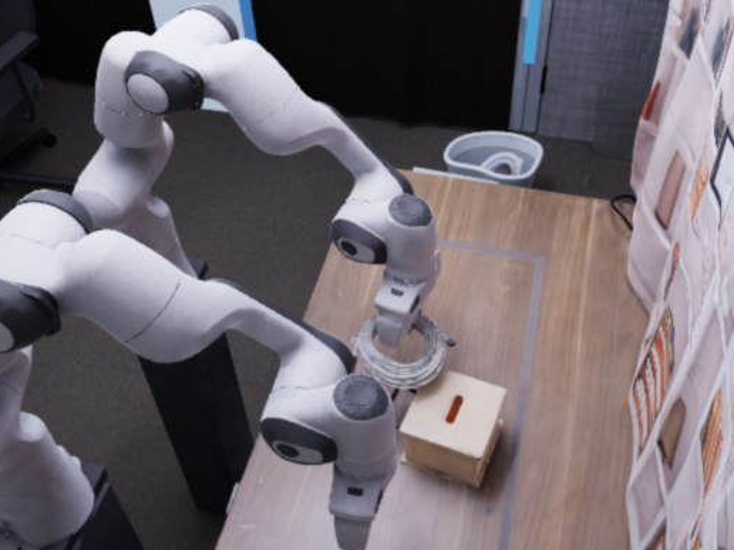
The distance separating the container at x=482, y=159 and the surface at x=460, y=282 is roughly 133 centimeters.
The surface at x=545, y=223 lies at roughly 199 centimeters from the camera.
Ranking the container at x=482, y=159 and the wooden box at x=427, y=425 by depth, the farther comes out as the container.
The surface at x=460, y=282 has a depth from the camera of 189 centimeters.
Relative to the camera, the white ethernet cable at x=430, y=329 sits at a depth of 160 centimeters.
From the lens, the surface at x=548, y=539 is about 150 centimeters away.
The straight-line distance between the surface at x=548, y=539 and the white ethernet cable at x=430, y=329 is 41 centimeters.
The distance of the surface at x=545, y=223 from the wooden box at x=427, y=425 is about 67 centimeters.
